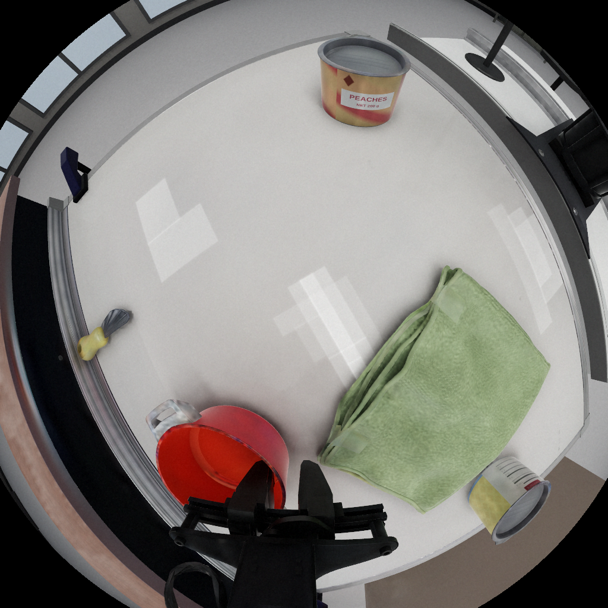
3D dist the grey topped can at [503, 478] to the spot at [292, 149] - 32.4 centimeters
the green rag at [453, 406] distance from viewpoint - 12.7 centimeters
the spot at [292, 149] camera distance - 16.2 centimeters
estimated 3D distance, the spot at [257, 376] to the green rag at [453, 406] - 13.4 centimeters
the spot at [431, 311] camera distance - 13.6 centimeters
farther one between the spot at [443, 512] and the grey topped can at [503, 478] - the spot at [443, 512]
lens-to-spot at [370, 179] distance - 15.6 centimeters
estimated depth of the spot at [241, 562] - 4.9 centimeters
